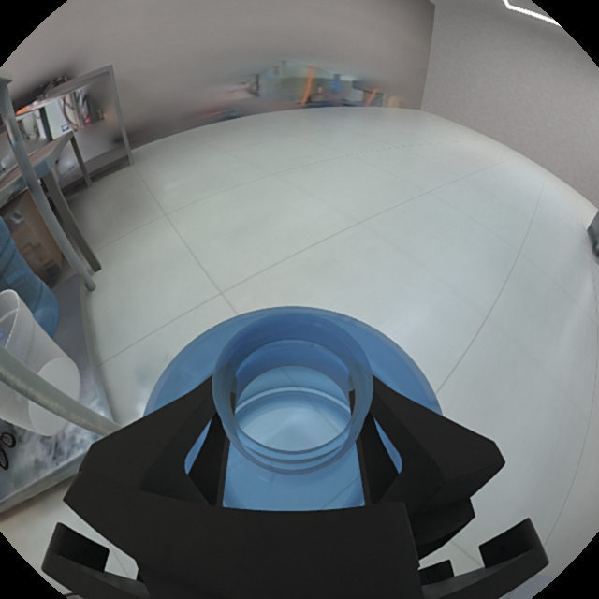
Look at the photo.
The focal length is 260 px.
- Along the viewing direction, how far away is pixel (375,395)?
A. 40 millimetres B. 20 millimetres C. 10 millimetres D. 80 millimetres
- D
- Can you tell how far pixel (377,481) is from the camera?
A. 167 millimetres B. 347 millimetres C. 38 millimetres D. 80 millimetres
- D
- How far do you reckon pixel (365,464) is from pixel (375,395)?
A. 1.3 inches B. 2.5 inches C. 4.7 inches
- A
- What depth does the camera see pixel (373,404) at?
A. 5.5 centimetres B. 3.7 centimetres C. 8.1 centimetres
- C
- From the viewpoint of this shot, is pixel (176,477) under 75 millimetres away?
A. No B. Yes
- B
